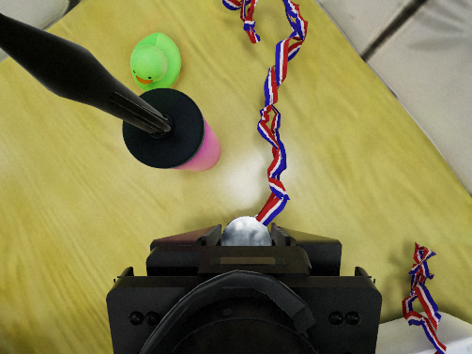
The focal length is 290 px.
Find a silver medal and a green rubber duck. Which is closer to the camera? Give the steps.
Silver medal: at (280, 196), depth ≈ 20.0 cm
Green rubber duck: at (160, 70), depth ≈ 25.2 cm
Compare the depths: 20.0 < 25.2
Closer to the camera: silver medal
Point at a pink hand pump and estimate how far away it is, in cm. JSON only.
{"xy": [159, 136], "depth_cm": 14.6}
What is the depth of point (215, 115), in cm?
28.4
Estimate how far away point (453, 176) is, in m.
0.282
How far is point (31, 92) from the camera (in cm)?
28.4
